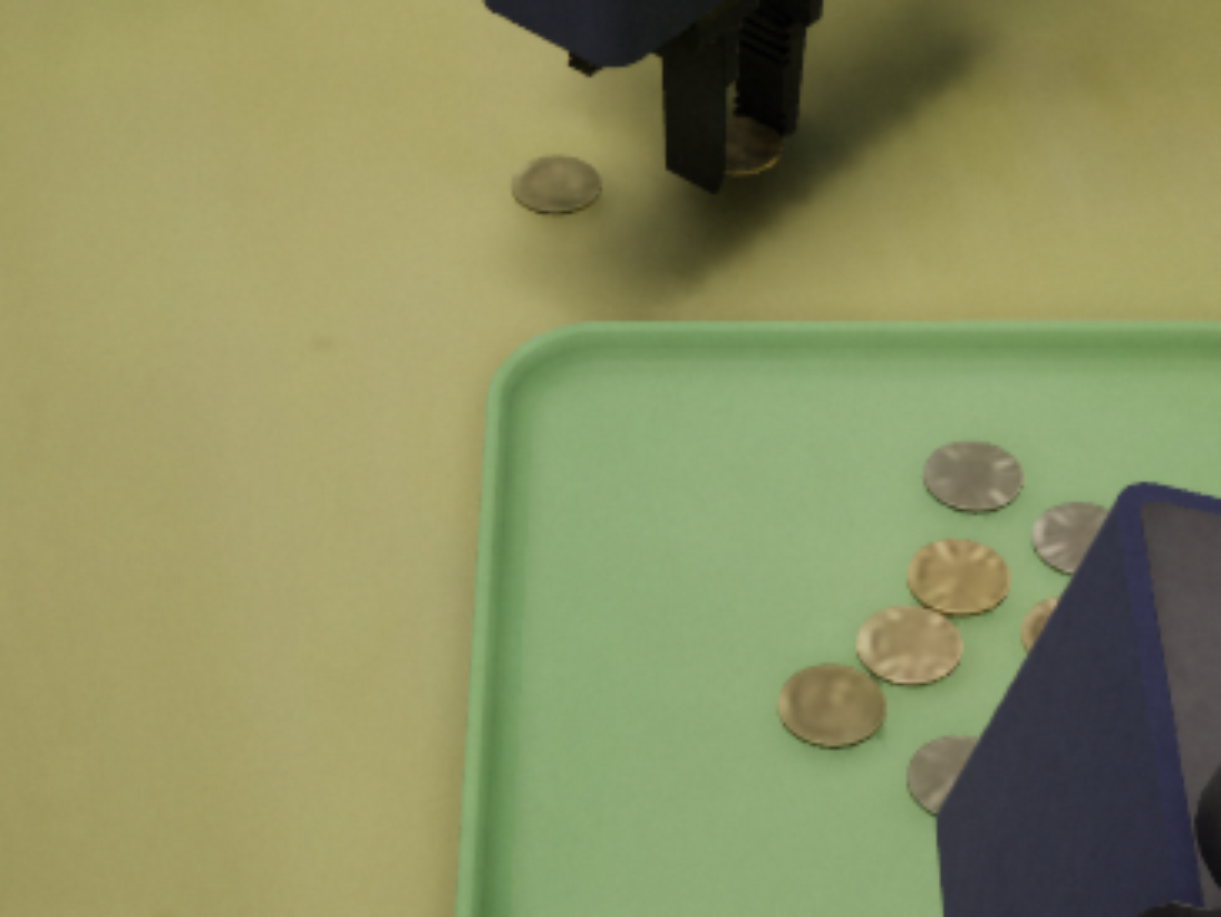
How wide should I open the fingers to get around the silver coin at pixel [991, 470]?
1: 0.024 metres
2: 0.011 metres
1
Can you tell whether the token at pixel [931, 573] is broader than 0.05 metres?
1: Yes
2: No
2
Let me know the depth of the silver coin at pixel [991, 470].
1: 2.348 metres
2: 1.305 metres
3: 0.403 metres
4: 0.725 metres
4
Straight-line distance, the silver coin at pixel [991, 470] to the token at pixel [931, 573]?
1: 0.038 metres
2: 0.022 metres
1
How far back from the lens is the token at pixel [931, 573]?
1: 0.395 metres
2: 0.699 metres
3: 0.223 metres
2
